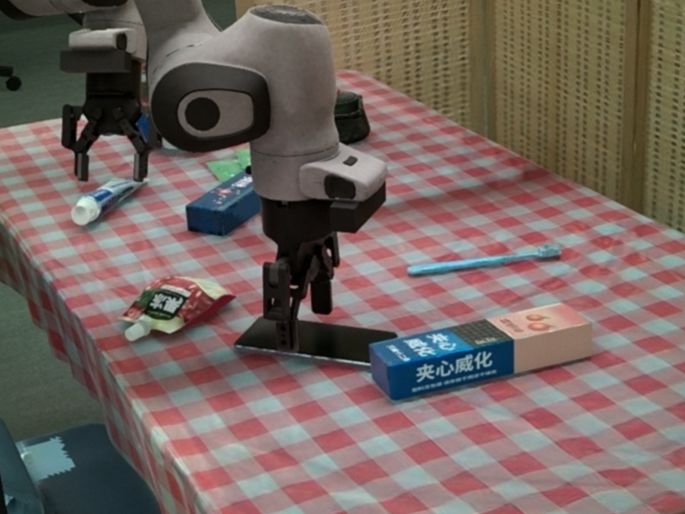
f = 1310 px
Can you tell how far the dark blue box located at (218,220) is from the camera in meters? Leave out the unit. 1.65
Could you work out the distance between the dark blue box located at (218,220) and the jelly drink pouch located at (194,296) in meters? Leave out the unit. 0.23
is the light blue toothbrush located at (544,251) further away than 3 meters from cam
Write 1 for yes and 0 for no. 0
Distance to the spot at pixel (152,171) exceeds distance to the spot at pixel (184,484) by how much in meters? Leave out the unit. 0.74
